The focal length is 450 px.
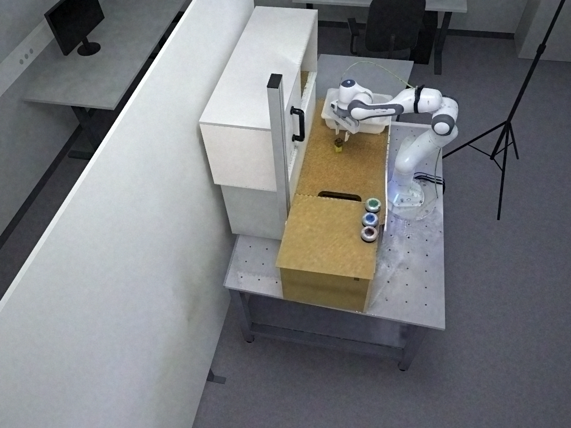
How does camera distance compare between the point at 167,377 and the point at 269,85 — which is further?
the point at 167,377

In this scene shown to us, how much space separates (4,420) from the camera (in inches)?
41.29

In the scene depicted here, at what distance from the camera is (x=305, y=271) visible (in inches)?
79.18

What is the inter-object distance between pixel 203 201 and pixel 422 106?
112.3 cm

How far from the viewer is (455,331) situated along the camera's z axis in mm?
2985

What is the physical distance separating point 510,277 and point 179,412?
7.887 feet

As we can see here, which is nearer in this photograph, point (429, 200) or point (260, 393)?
point (429, 200)

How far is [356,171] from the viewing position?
8.316 ft

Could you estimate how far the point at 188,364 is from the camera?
89.93 inches

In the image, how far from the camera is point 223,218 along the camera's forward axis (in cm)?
255.6

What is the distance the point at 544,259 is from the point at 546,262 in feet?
0.08

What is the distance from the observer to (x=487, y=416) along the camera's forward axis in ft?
8.73

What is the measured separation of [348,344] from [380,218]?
0.89m

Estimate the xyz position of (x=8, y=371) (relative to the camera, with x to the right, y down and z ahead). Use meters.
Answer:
(-0.640, 0.364, 1.040)

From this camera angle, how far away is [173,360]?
2.08 meters

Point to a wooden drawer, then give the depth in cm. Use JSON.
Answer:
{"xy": [354, 198], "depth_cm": 222.4}

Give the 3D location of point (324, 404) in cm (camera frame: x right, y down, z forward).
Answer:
(24.0, 116.4, 274.2)
